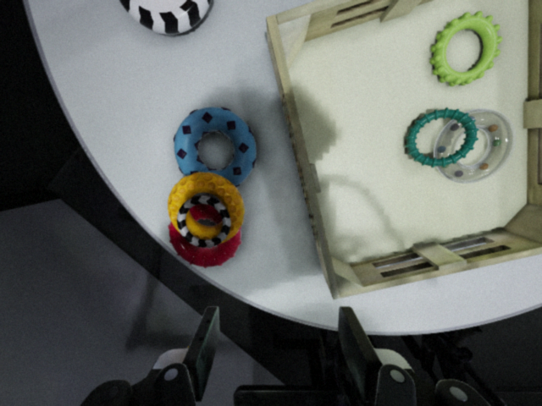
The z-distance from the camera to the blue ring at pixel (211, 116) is 22.7 cm.
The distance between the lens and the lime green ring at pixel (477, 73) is 22.4 cm.
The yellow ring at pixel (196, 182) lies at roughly 22.3 cm from the camera.
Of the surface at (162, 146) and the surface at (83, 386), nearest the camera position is the surface at (162, 146).
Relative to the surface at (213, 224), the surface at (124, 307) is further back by 95.0 cm.
